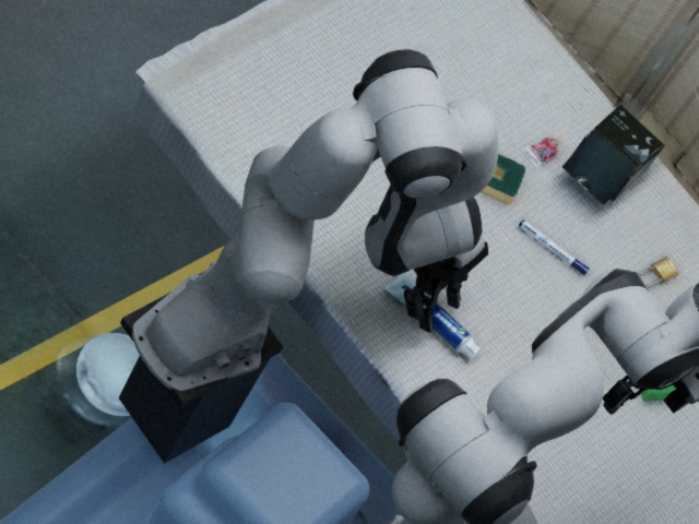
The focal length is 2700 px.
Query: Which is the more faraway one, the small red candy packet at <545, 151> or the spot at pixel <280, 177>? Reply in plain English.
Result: The farther one is the small red candy packet at <545, 151>.
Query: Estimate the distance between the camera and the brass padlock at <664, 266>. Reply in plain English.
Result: 4.62 meters from the camera.
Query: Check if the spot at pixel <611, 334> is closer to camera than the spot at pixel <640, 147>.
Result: yep
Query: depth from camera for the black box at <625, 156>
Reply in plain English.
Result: 4.59 meters.
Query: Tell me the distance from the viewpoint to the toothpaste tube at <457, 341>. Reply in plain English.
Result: Approximately 4.41 meters.
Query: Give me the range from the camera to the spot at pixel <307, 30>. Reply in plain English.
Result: Approximately 4.66 meters.
